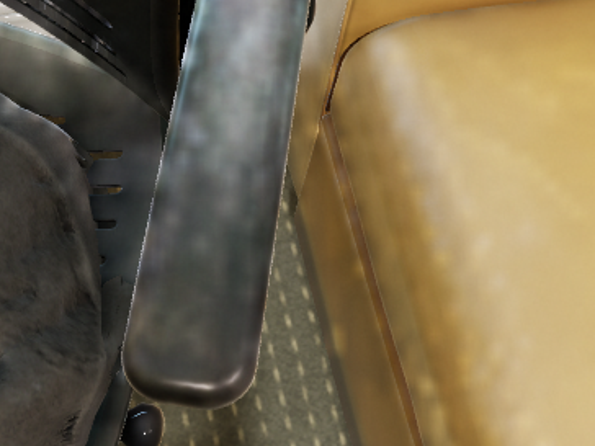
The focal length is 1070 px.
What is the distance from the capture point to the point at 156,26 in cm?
50.9

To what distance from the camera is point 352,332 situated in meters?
0.943

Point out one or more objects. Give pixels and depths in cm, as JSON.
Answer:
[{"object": "black office chair", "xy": [205, 53], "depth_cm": 45.2}]

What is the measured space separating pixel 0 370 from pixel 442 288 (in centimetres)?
30.6

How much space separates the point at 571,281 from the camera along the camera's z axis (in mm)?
718

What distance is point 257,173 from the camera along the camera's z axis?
0.432m

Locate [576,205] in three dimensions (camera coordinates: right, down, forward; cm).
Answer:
(19.3, -1.3, 73.8)

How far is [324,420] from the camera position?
111.4 cm

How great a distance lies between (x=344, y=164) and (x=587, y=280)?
0.254 m

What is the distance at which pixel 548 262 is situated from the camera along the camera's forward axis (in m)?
0.723

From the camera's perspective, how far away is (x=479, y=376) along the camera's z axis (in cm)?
70.3

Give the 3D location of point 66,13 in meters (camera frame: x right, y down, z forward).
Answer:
(-0.124, -0.113, 0.574)

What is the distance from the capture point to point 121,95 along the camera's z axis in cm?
70.6
